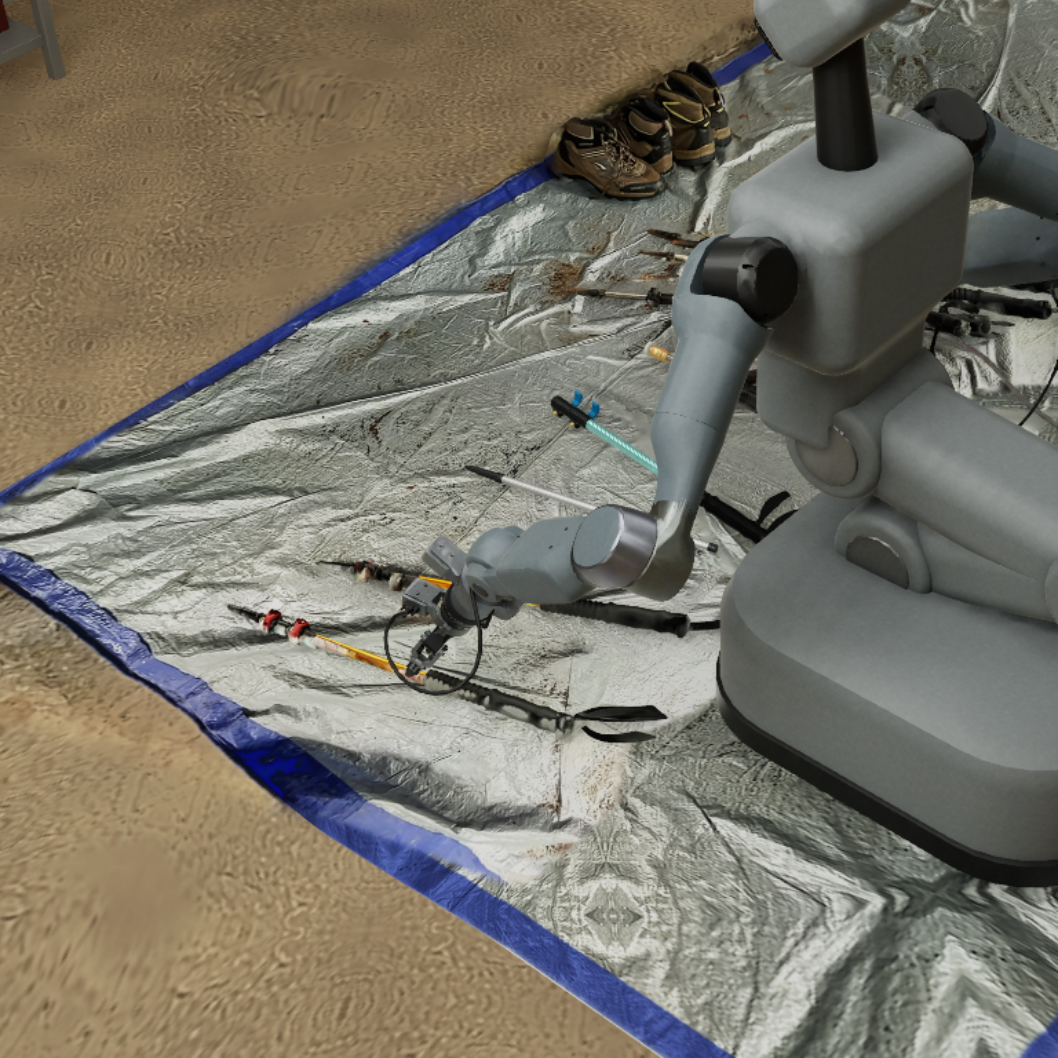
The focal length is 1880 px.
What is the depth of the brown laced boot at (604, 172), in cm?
379.3
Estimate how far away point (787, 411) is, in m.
2.45
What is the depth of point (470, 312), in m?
3.53
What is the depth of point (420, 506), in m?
3.09
